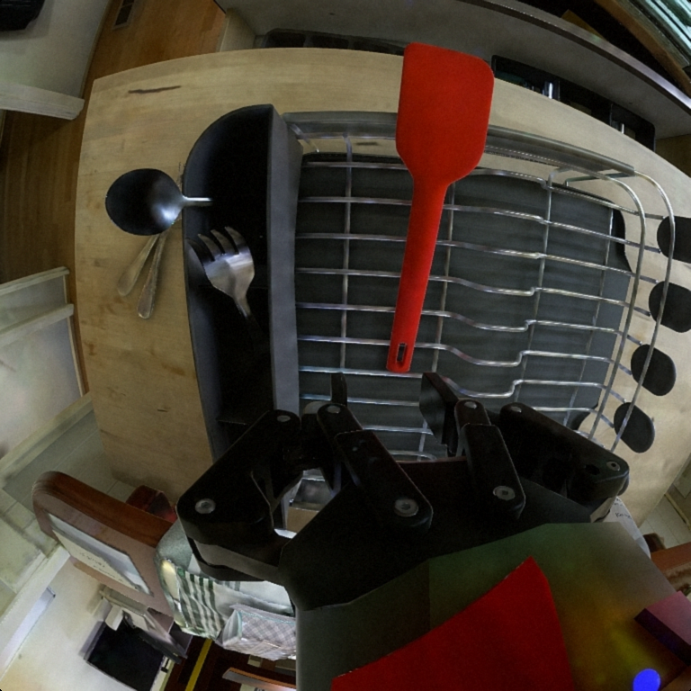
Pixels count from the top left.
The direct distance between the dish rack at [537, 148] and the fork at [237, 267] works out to 223 mm.
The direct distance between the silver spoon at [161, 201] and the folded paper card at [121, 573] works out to 521 mm.
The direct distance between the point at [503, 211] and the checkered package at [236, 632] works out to 485 mm.
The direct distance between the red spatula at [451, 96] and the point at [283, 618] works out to 473 mm.
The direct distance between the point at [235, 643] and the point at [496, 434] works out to 392 mm.
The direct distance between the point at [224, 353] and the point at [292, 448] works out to 138 mm.
